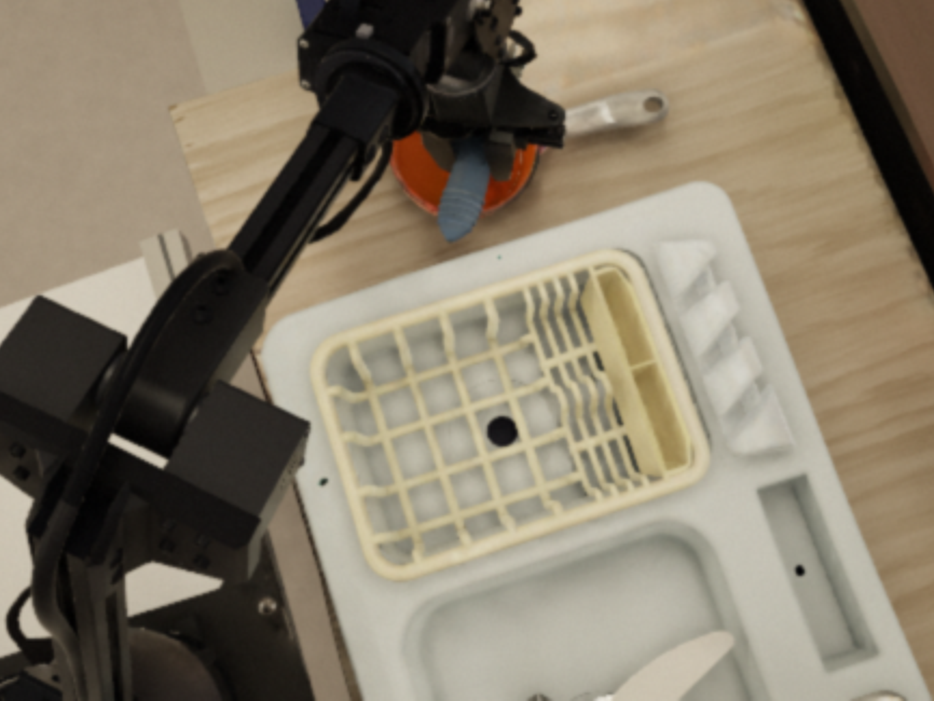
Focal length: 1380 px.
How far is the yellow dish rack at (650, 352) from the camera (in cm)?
72.5
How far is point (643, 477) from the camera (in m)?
0.713
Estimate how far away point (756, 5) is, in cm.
86.9
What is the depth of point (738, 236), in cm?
74.7
